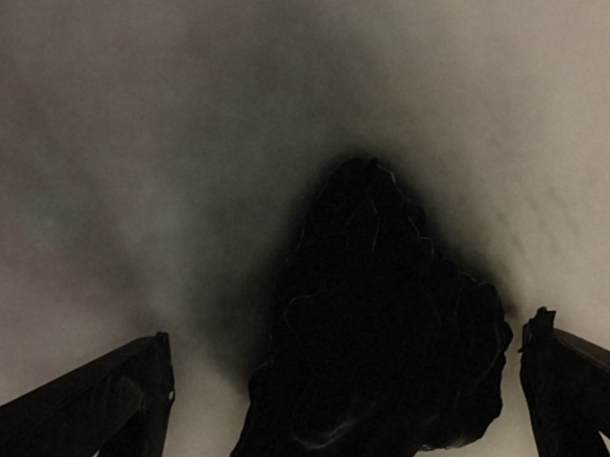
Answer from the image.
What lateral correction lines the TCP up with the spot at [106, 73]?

Approximately 4.8 cm left.

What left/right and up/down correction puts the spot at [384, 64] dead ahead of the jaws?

Shift 0.8 cm right and 5.6 cm up.

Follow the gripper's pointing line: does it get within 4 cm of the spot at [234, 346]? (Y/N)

Y

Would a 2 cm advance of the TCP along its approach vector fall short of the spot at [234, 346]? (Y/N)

N

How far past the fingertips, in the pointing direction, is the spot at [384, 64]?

About 2.0 cm.

